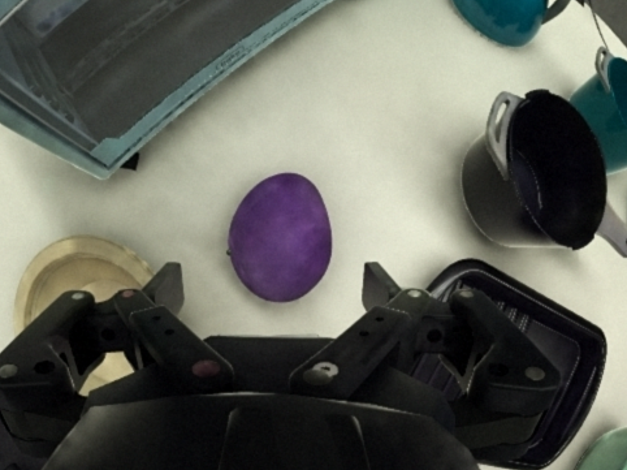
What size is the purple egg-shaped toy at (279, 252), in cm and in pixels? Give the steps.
Real size ~ 8.3 cm
Edges: (279, 173), (279, 301)
Size in the image = 301 - 173 = 128 px
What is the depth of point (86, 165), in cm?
20.8
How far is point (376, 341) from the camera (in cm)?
7.3
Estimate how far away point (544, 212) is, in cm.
24.9
